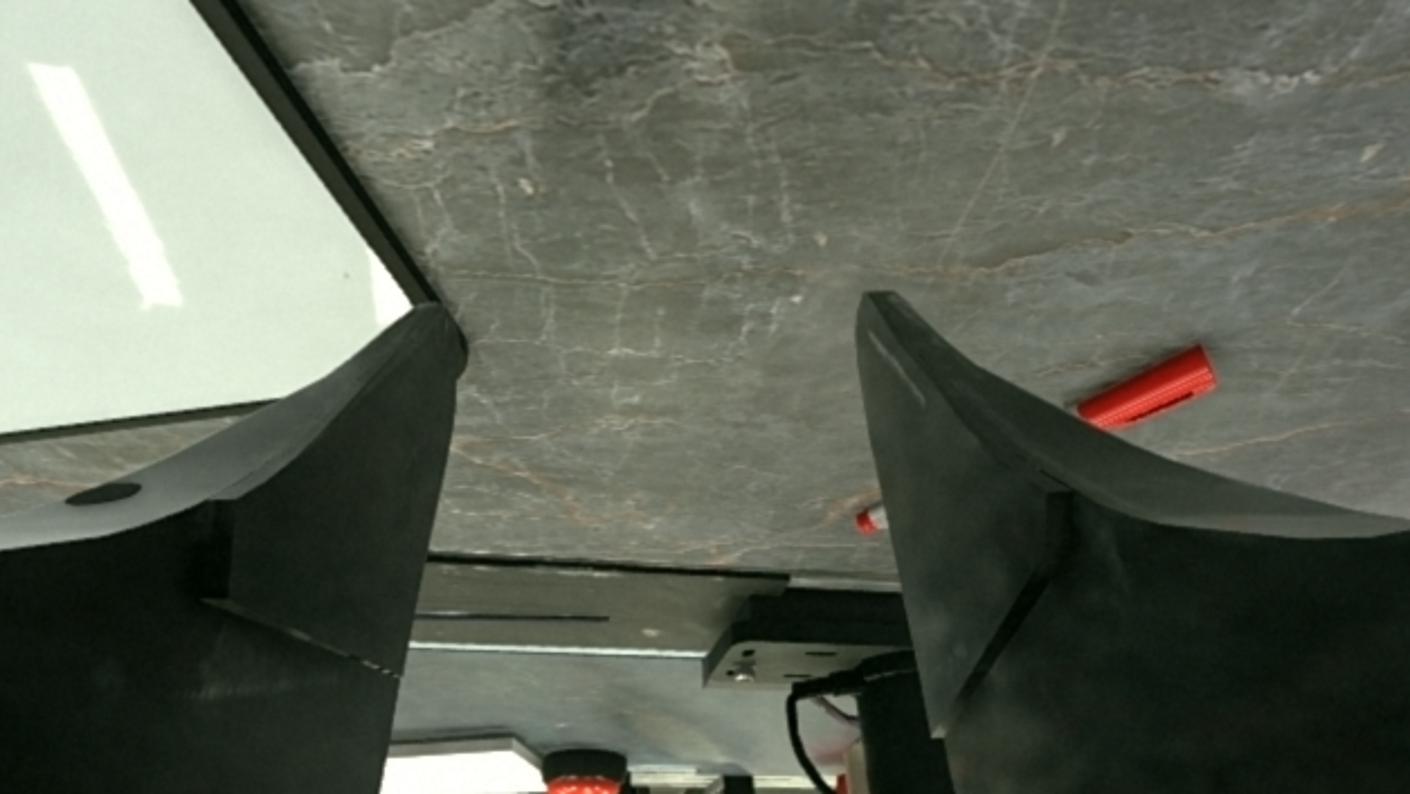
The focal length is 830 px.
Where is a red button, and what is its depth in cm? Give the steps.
Location: (583, 765)
Edges: (539, 776), (624, 776)
Span in the image = 624 - 539 = 85 px
Physical span ~ 6.9 cm
Depth = focal length * physical span / span in the image = 830 * 6.9 / 85 = 67.4 cm
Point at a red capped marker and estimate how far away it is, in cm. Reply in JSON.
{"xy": [1143, 403], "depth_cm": 25.2}
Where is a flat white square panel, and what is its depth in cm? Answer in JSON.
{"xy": [444, 772], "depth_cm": 69.4}
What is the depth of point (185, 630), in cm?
7.4
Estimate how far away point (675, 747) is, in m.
0.686
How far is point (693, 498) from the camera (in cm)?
32.2
